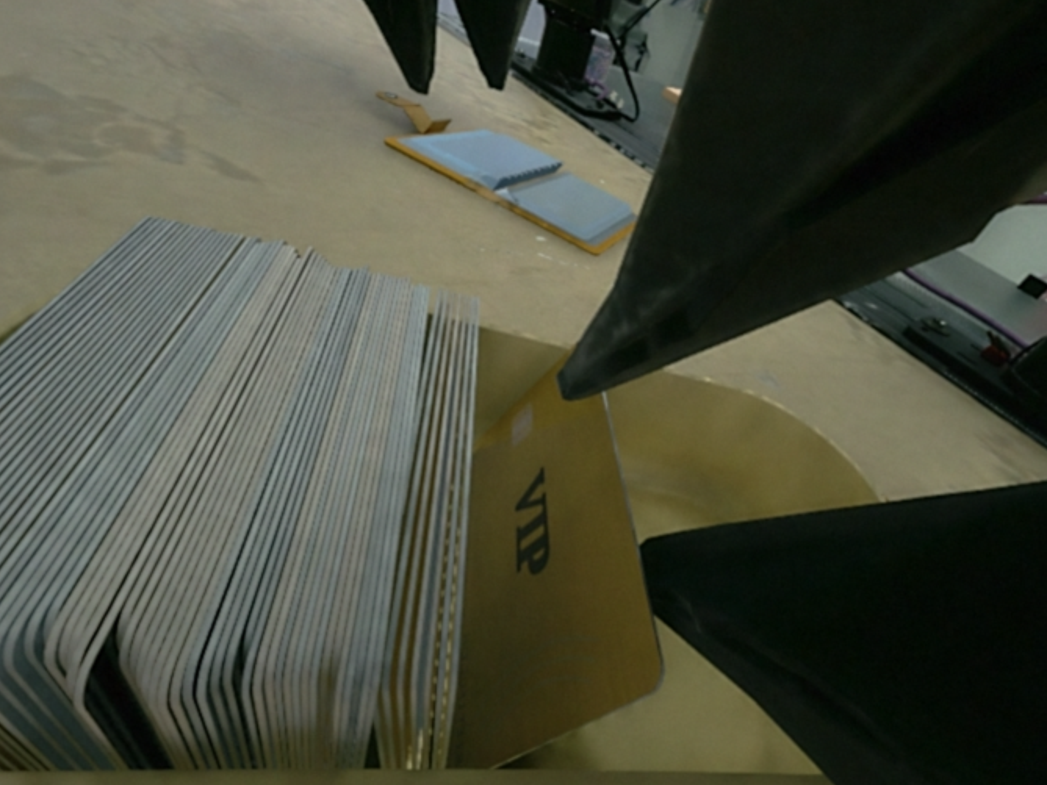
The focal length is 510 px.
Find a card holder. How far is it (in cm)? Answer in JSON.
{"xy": [576, 222], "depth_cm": 31.2}
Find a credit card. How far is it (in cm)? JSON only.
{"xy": [457, 613], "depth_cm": 6.2}
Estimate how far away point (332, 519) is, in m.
0.064
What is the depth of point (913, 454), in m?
0.260
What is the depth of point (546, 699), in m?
0.084
